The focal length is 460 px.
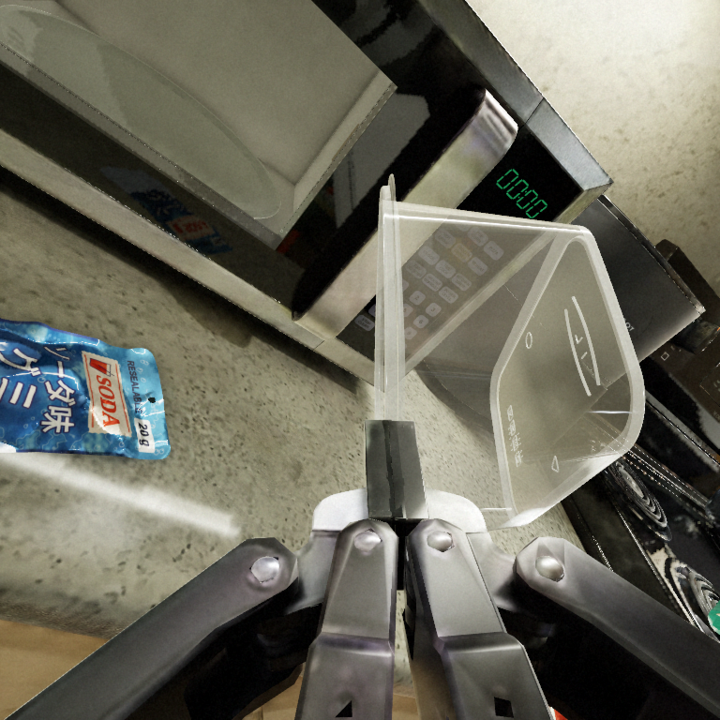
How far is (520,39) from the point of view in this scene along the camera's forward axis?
0.60 metres

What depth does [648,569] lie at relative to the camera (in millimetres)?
527

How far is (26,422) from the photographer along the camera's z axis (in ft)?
0.72

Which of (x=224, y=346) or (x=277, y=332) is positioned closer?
(x=224, y=346)

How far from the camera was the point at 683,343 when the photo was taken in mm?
757

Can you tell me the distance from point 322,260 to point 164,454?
0.583 ft

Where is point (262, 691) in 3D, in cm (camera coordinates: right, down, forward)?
(-1.8, 6.0, 8.4)

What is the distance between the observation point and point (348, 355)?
1.356ft

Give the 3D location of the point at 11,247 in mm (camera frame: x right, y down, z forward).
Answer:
(-220, -71, 294)

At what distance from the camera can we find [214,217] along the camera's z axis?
1.072ft

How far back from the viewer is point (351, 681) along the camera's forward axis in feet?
0.20

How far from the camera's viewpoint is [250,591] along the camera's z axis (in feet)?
0.25

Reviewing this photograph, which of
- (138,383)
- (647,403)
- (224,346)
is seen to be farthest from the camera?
(647,403)

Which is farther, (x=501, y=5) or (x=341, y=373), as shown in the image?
(x=501, y=5)

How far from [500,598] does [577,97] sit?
0.75m

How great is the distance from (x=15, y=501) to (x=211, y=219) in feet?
0.69

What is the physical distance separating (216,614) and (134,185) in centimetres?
31.1
